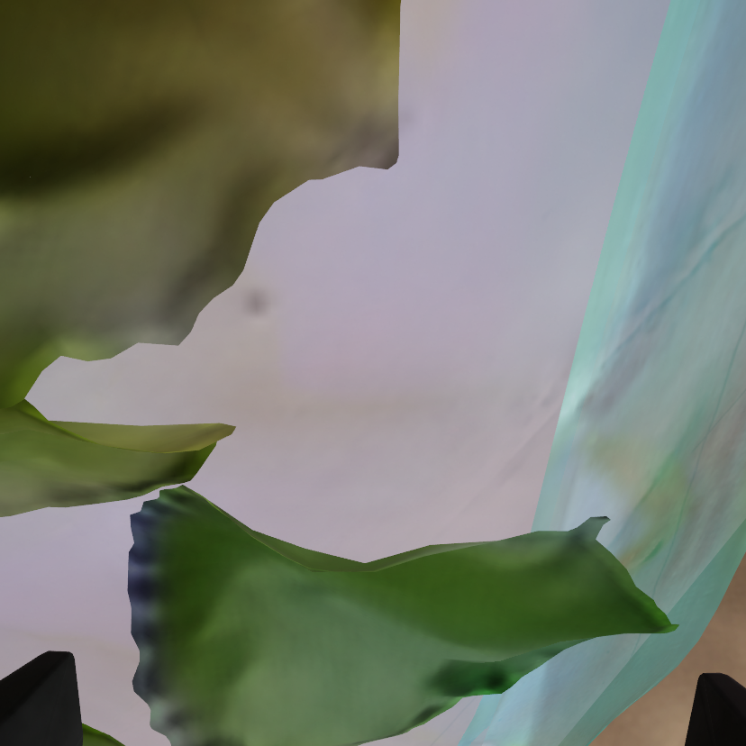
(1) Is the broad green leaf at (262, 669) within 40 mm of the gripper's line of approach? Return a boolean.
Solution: true
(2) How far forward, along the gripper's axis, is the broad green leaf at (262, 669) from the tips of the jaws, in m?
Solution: about 0.013 m
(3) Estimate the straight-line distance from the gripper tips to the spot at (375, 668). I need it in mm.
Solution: about 13 mm
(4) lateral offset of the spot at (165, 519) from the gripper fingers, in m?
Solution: left by 0.024 m
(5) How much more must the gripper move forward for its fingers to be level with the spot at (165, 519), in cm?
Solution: about 0.5 cm
